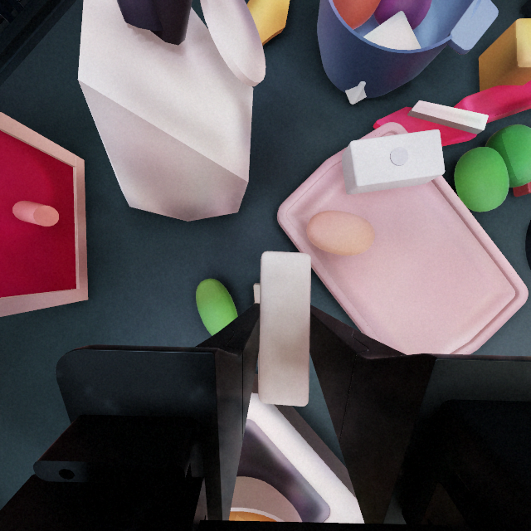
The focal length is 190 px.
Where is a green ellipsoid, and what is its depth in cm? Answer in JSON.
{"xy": [490, 168], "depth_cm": 16.2}
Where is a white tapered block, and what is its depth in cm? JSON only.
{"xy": [130, 80], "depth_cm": 7.2}
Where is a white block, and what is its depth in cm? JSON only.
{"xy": [392, 153], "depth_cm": 15.9}
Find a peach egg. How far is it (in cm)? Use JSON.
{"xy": [354, 241], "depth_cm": 15.2}
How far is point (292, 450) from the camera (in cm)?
15.9
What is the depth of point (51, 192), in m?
0.164
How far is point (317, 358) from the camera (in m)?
0.082
